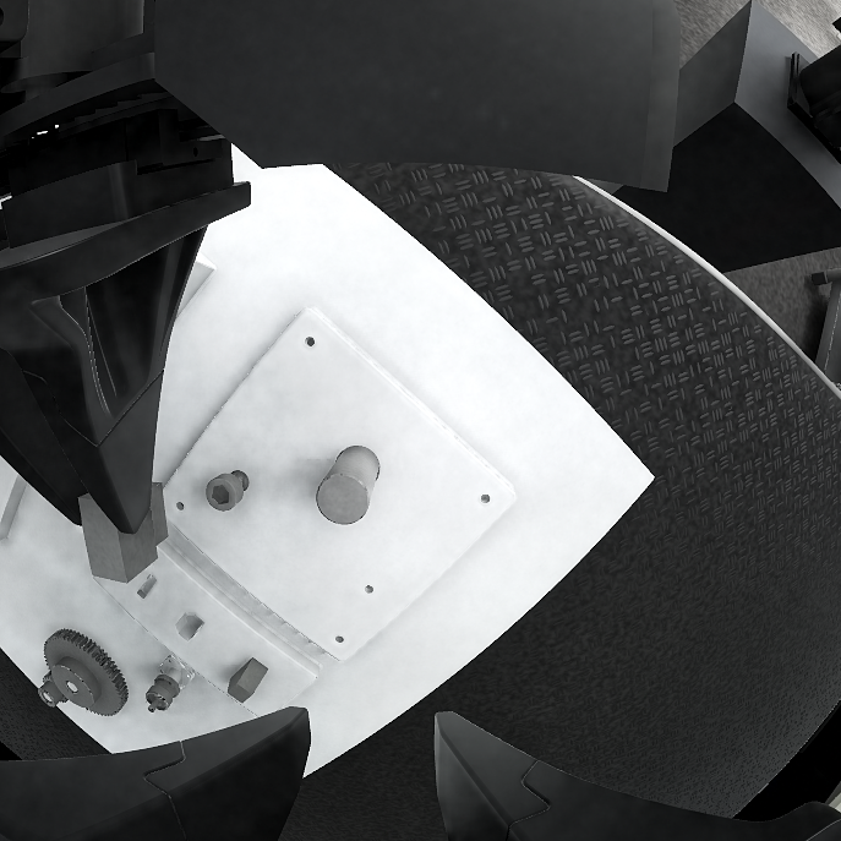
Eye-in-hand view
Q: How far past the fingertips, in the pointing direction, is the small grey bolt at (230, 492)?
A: 6.7 cm
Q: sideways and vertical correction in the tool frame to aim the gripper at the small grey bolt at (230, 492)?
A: left 5.6 cm / up 4.3 cm
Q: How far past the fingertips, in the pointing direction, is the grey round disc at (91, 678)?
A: 10.3 cm
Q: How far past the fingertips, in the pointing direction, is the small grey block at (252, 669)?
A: 9.6 cm
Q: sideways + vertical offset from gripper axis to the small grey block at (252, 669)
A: left 6.4 cm / down 4.5 cm
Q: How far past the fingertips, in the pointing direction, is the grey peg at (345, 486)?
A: 4.4 cm
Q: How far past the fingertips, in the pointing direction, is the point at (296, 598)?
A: 9.5 cm
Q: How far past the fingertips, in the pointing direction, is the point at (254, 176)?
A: 7.2 cm
